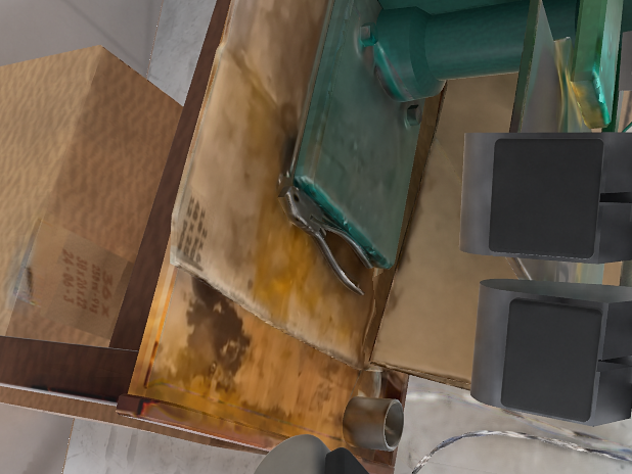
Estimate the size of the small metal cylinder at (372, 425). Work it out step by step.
Physical size ≈ 6.3 cm
Opposite edges: (370, 448), (376, 397)
Size in the image = √((376 - 370)² + (448 - 397)²) = 51 px
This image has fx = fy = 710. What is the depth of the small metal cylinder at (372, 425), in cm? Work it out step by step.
Distance = focal length × physical size / size in the image = 710 × 6.3 / 51 = 87.7 cm
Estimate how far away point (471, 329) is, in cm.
93.1
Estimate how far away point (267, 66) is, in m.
0.699
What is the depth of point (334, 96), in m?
0.762
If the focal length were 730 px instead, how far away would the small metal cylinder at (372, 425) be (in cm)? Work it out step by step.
Distance = focal length × physical size / size in the image = 730 × 6.3 / 51 = 90.2 cm
